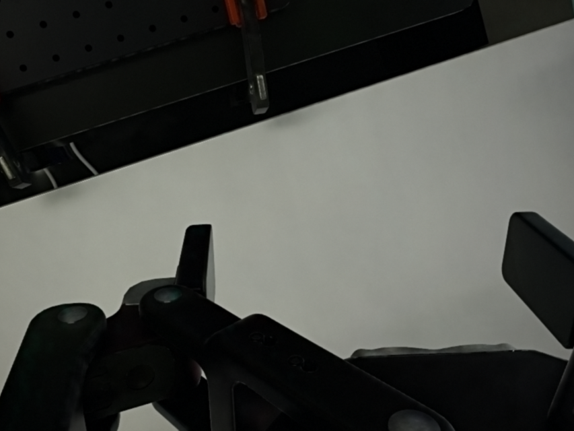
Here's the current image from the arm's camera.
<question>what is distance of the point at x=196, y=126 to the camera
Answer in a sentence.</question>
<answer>The depth is 128.2 centimetres.</answer>
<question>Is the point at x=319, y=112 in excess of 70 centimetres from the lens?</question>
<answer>No</answer>
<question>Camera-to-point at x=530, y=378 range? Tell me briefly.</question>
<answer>Roughly 9.1 centimetres.</answer>
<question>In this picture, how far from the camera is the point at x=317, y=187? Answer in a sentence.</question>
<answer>It's 49.2 centimetres away.</answer>
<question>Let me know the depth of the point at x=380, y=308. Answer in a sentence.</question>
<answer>The point at x=380, y=308 sits about 52.3 centimetres away.</answer>
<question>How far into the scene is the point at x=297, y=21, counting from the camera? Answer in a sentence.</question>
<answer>It's 45.0 centimetres away.</answer>
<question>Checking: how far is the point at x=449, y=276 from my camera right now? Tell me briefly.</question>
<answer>Estimated at 53.0 centimetres.</answer>
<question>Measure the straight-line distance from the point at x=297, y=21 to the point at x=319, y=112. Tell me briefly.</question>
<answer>Roughly 7.8 centimetres.</answer>
